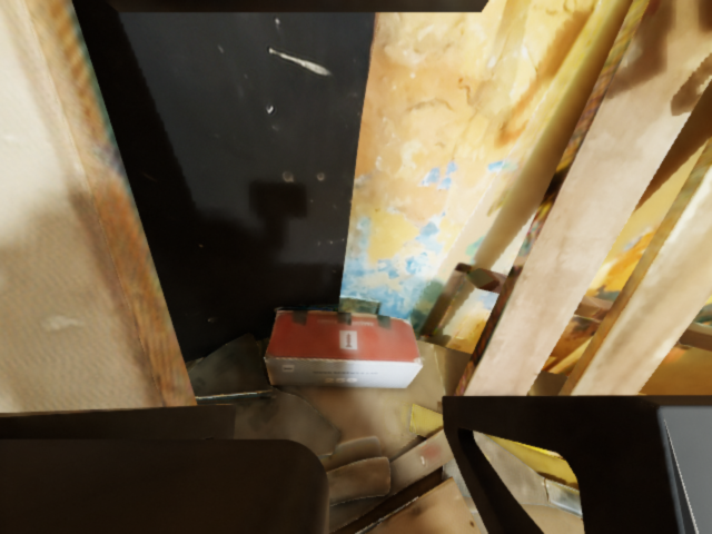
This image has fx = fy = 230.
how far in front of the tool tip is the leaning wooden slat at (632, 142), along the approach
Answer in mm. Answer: 63 millimetres.
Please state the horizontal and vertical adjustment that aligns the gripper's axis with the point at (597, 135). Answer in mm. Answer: Right: 208 millimetres; up: 185 millimetres.
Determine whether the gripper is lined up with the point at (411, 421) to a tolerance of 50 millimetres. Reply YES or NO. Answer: NO.
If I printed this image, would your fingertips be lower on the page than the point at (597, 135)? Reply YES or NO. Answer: YES.
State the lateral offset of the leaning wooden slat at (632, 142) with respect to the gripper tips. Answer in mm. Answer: Right: 236 millimetres.
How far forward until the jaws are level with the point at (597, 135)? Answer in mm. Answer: 63 millimetres.
